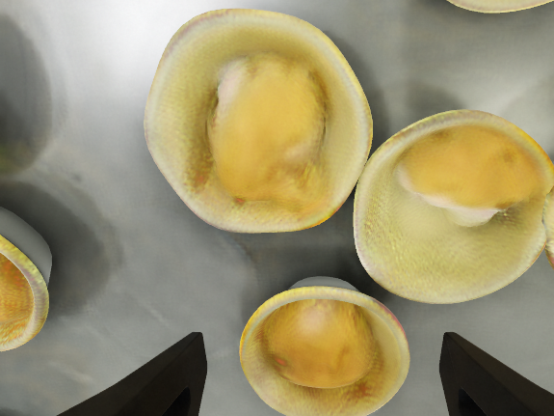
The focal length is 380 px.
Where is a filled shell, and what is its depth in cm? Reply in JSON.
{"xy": [445, 181], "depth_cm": 9.7}
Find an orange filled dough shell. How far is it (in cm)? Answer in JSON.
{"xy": [285, 346], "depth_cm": 11.9}
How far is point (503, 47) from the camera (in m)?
0.102
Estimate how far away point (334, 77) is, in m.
0.088
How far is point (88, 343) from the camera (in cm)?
14.3
